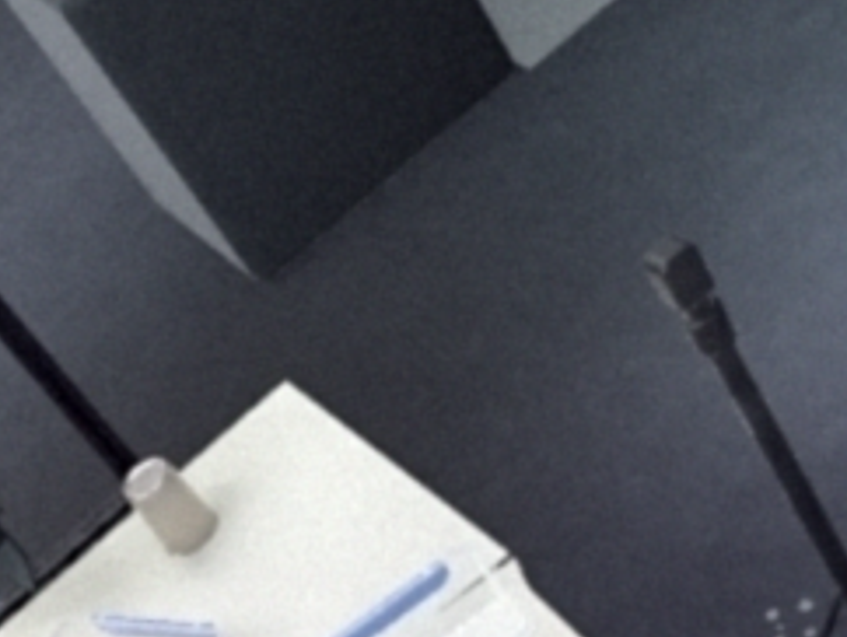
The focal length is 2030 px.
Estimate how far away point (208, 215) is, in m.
3.47
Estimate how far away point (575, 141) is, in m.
3.42
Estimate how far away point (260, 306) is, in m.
3.54
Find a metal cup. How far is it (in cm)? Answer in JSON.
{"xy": [176, 519], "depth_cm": 182.7}
